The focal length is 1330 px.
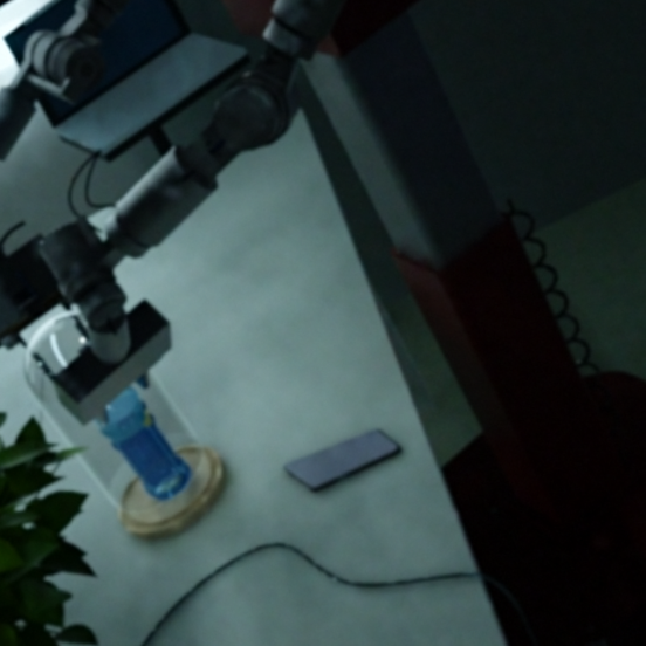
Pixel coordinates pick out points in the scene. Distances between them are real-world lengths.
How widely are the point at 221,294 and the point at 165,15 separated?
85.3 centimetres

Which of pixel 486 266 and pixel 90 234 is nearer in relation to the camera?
pixel 90 234

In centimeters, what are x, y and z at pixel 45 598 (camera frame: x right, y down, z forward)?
(-29.7, 29.5, 142.1)

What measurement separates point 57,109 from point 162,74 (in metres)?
0.224

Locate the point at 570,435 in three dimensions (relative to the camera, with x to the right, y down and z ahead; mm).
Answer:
(374, 171, 2009)

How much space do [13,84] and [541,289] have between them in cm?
80.0

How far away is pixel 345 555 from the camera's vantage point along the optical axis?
1.606 meters

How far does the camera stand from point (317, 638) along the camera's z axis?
1.520 m

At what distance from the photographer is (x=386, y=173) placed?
1.740 m

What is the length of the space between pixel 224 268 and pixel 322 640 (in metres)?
0.925

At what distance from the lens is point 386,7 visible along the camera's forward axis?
1.561 meters

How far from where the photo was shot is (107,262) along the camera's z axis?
139.6 cm

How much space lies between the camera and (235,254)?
2320mm

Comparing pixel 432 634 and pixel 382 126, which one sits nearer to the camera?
pixel 432 634

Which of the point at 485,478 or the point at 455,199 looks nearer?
the point at 455,199

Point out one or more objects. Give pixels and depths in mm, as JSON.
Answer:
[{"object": "phone", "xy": [309, 467], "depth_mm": 1754}]

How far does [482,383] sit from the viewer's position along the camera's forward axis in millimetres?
1941

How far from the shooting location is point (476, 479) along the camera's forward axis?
2270mm
